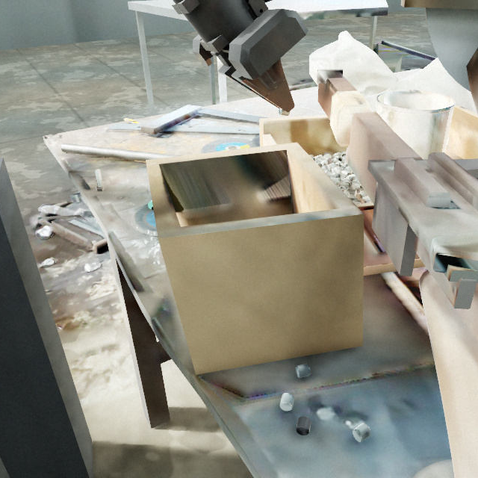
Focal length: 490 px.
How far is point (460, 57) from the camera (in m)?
0.17
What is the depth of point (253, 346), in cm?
38.5
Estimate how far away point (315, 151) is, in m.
0.74
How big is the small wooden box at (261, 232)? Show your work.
Physical size: about 18.9 cm
Opposite edges: (248, 148), (281, 359)
Size in pixels = sqrt((281 - 248)^2 + (359 - 148)^2) = 214 px
